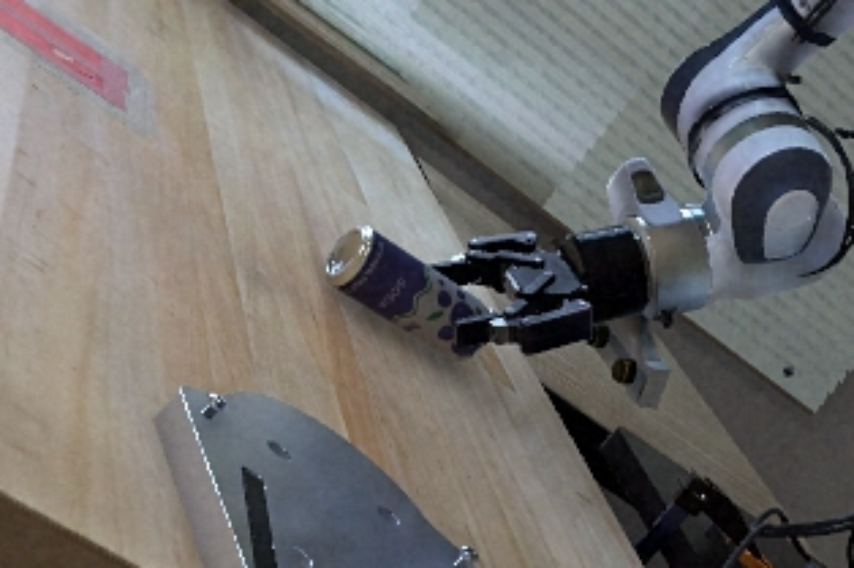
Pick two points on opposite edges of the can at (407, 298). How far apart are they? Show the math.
True size ≈ 5.1 cm
Edges: (391, 323), (428, 266)
Size in the image = √((428 - 391)² + (323 - 266)²) = 68 px
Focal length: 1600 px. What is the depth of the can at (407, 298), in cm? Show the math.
Distance = focal length · true size / size in the image = 1600 · 5.1 / 68 = 120.0 cm
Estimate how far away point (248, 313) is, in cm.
101.4
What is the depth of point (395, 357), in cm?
117.3
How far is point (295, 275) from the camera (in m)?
1.168
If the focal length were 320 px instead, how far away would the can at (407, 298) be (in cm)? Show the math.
Distance = focal length · true size / size in the image = 320 · 5.1 / 68 = 24.0 cm
